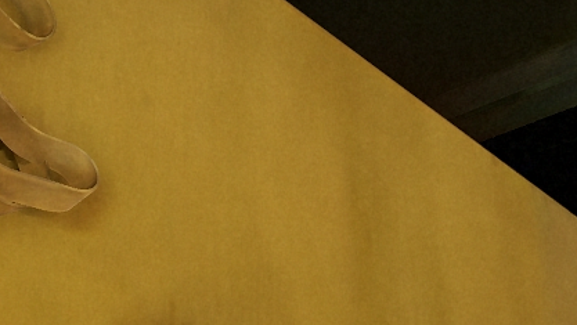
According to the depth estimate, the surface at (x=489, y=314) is 70.2 centimeters from the camera.
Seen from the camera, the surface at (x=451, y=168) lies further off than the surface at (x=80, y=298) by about 26.1 centimeters.
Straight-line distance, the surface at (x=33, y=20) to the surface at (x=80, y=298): 9.3 centimeters.
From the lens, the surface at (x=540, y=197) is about 80.4 centimeters away.
